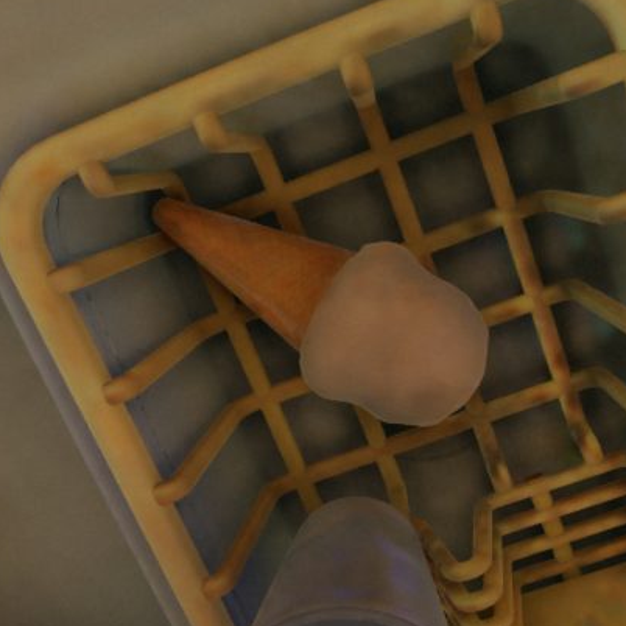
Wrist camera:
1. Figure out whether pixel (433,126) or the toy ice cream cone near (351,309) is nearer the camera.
The toy ice cream cone near (351,309)
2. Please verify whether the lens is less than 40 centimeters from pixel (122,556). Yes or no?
Yes
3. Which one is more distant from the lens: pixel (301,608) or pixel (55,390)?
Pixel (55,390)
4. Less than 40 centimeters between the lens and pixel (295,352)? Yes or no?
Yes
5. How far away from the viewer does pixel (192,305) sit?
22.1 centimeters
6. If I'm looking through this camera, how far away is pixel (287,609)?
14.7 centimeters
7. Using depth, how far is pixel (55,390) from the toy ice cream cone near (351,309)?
6.7 centimeters
